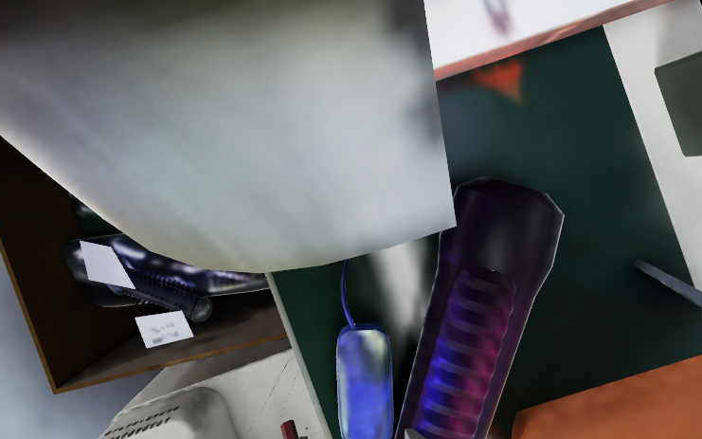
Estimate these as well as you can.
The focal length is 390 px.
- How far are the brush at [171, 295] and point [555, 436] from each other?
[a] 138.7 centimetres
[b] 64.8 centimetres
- [b] 64.8 centimetres
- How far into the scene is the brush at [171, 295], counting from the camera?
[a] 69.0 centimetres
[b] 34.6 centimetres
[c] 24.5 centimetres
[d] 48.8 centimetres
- [a] 69.0 centimetres
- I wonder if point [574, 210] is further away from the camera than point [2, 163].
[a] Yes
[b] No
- [b] No
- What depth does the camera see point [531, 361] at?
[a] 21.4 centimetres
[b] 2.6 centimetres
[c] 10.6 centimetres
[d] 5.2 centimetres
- [a] 21.4 centimetres
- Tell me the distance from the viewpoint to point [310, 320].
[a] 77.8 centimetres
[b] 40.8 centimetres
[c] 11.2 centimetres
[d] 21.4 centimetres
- [d] 21.4 centimetres
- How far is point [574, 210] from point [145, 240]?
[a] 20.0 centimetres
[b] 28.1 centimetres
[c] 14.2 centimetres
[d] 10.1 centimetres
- [a] 20.0 centimetres
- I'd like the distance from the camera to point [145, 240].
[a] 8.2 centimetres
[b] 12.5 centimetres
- [b] 12.5 centimetres
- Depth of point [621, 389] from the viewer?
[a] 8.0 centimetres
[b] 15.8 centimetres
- [b] 15.8 centimetres
